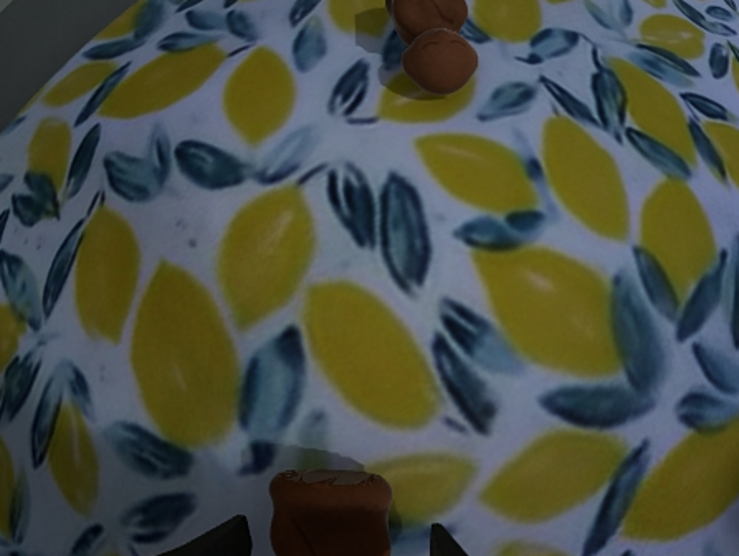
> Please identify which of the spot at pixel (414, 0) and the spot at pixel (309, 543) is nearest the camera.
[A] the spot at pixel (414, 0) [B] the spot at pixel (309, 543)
[B] the spot at pixel (309, 543)
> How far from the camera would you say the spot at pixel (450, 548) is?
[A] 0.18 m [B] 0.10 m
[B] 0.10 m
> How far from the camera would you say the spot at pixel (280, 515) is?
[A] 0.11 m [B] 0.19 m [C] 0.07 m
[A] 0.11 m
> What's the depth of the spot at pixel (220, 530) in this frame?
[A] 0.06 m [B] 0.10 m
[B] 0.10 m
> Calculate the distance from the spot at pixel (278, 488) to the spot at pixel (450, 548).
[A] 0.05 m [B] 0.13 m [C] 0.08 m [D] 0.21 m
[A] 0.05 m
